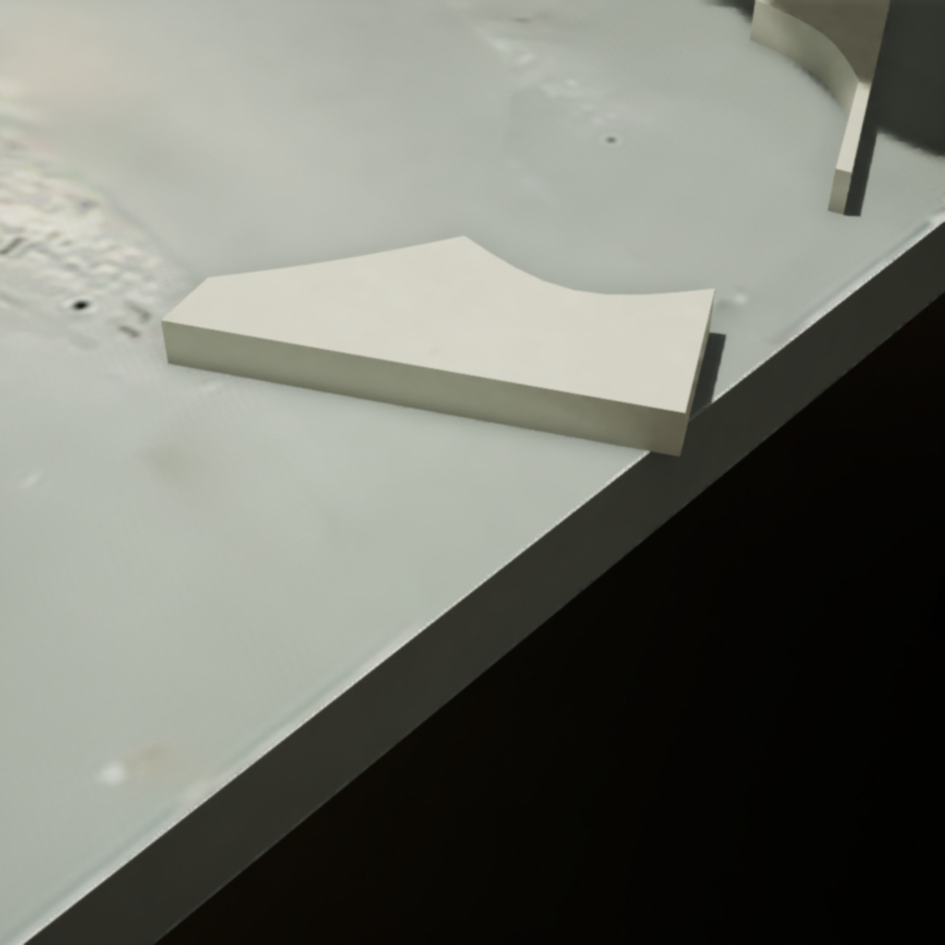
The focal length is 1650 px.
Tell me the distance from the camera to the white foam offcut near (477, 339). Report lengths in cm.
25.6 centimetres
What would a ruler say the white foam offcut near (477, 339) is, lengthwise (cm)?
8.1 centimetres
